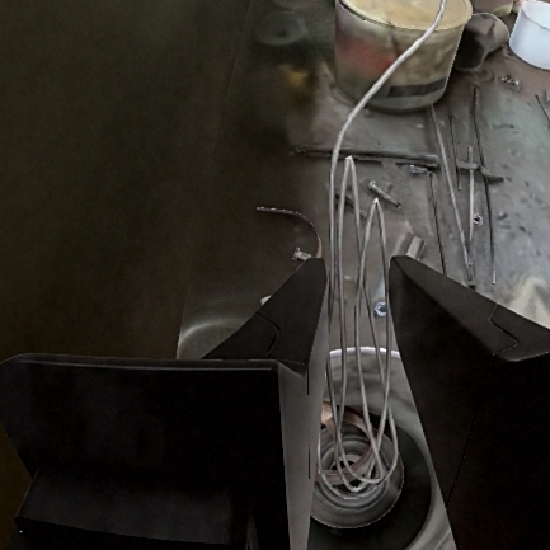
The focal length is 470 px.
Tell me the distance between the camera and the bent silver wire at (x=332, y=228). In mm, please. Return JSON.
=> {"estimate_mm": 108}
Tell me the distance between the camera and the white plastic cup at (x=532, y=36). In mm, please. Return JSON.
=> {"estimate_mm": 386}
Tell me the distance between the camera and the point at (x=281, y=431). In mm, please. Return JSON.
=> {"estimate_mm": 40}
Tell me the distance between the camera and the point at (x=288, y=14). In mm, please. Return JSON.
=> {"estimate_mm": 468}
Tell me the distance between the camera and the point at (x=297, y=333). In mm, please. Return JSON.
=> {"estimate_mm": 69}
